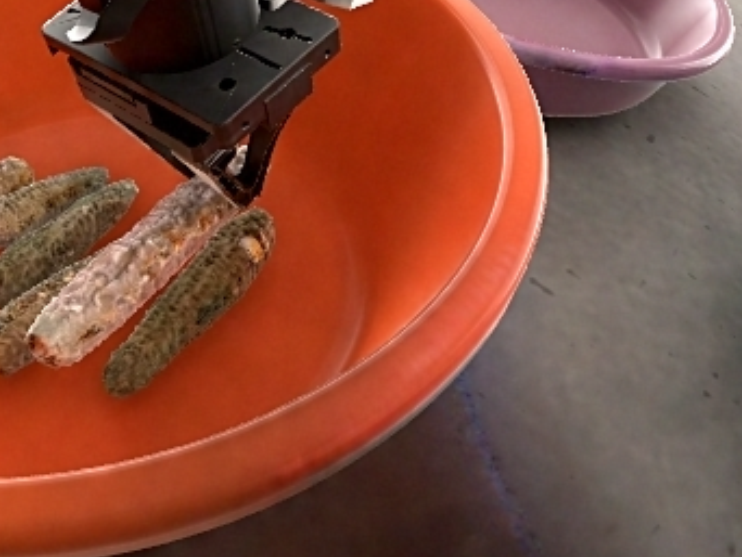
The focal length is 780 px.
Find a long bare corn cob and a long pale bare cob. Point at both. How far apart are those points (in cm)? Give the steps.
Long bare corn cob: pixel (129, 371), depth ≈ 34.3 cm
Long pale bare cob: pixel (66, 343), depth ≈ 28.6 cm
Difference in the image plane ≈ 1.5 cm
Depth difference = 34.3 - 28.6 = 5.7 cm
Straight-line distance = √(difference in the image plane² + depth difference²) = √(1.5² + 5.7²) = 5.9 cm
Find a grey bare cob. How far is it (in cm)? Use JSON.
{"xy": [24, 258], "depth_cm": 35.9}
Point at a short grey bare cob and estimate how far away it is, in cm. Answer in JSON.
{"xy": [9, 211], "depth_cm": 36.4}
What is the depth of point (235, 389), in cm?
36.7
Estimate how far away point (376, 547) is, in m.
0.34
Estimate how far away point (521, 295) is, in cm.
42.5
